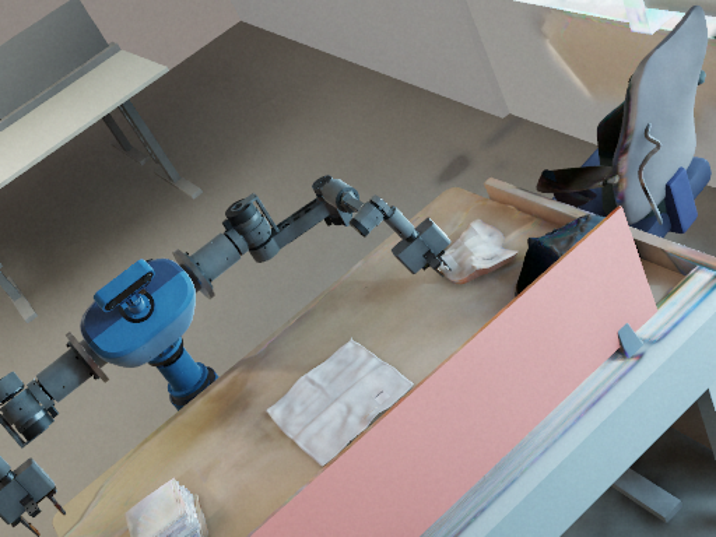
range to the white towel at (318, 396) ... 2.40 m
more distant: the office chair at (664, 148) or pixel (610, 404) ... The office chair at (664, 148)
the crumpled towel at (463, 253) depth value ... 2.56 m
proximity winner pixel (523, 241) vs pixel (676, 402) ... Pixel (676, 402)
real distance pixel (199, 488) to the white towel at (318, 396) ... 0.38 m
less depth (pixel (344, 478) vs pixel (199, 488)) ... Pixel (344, 478)
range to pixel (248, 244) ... 2.58 m
